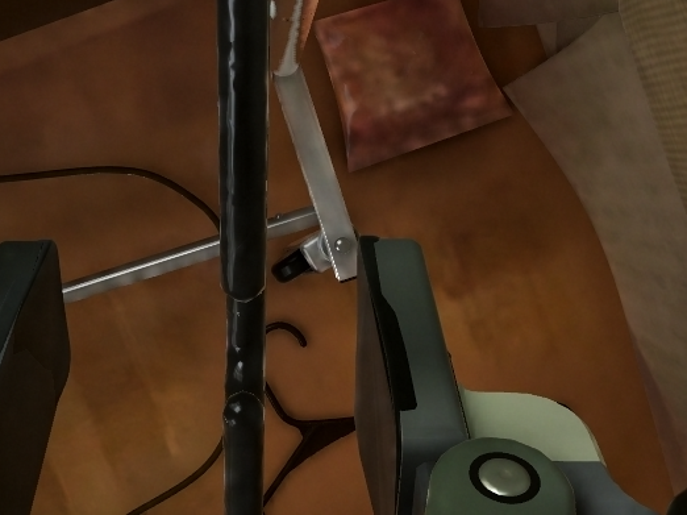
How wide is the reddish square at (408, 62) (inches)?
I'd say 5.1 in.
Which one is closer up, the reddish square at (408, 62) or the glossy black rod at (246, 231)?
Should be the glossy black rod.
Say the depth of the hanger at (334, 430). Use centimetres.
Estimated at 87.8 cm.
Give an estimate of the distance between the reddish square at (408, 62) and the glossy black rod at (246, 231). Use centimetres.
71.3 cm or so.
